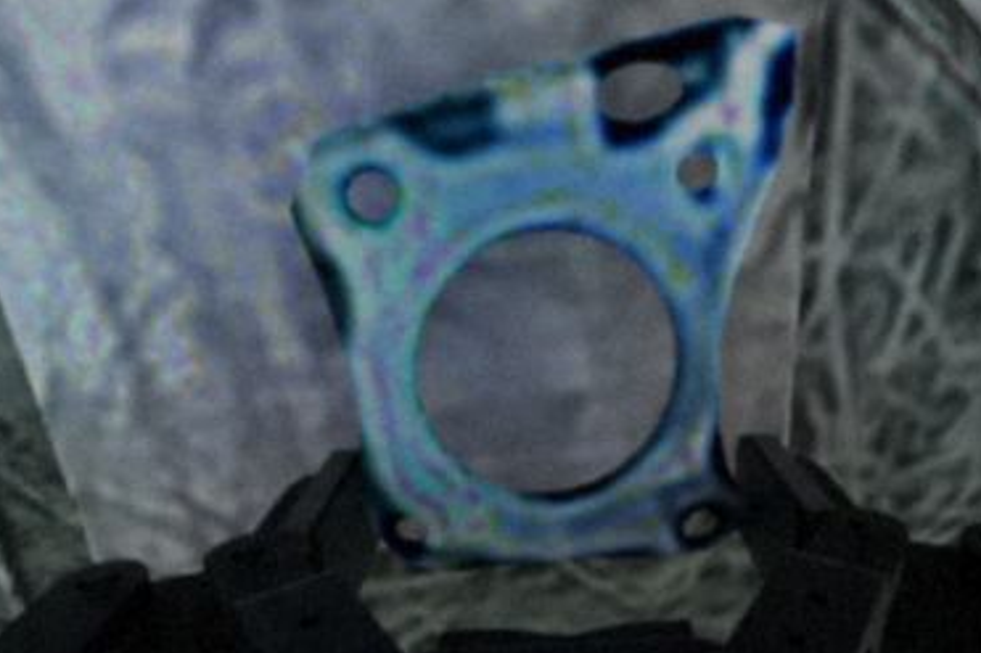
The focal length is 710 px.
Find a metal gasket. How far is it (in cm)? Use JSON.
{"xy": [506, 149], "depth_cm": 11.9}
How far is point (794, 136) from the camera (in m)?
0.160
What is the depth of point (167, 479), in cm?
18.5
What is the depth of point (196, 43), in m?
0.149
